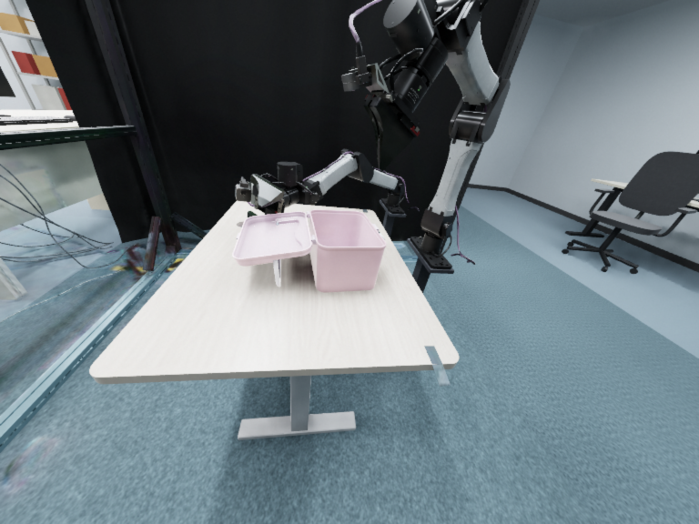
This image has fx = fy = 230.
the spot at pixel [248, 305] depth value (millimetres)	484
the spot at pixel [93, 111] depth value (millimetres)	1140
the spot at pixel [476, 67] depth value (millimetres)	464
